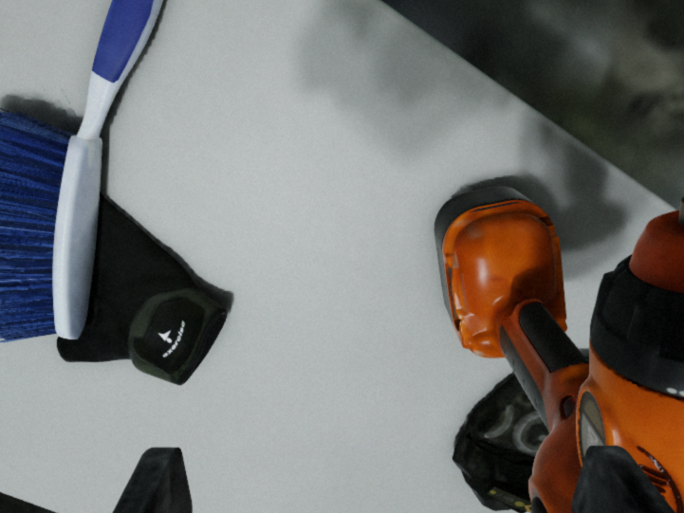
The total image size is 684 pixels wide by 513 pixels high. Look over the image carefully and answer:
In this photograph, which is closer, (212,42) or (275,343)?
(212,42)

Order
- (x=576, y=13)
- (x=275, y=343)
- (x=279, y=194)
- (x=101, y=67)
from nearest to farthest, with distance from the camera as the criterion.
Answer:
(x=101, y=67)
(x=279, y=194)
(x=275, y=343)
(x=576, y=13)

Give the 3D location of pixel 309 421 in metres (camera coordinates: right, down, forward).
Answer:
(-0.032, 0.163, 0.441)

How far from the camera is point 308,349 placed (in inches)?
15.97

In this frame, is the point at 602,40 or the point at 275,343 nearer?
the point at 275,343

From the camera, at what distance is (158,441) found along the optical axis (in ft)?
1.482

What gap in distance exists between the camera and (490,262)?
29.6cm

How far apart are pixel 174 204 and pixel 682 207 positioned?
321 millimetres

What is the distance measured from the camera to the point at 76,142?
29.7 centimetres

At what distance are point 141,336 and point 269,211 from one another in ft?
0.482

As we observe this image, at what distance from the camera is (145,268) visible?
0.358 metres

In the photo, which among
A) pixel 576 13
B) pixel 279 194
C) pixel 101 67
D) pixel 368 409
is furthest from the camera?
pixel 576 13

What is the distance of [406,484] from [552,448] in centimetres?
32.6

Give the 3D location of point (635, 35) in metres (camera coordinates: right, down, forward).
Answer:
(0.702, -0.529, 1.086)

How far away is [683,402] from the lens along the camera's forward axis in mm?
117

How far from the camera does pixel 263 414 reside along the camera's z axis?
437 millimetres

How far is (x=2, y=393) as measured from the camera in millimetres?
427

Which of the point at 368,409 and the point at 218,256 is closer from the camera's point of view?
the point at 218,256

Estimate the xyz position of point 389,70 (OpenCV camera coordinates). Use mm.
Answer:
(33, -129, 311)

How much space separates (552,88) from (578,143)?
0.939 m

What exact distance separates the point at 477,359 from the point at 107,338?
32.4cm

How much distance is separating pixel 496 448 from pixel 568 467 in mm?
273

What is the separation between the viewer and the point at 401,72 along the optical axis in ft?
1.022
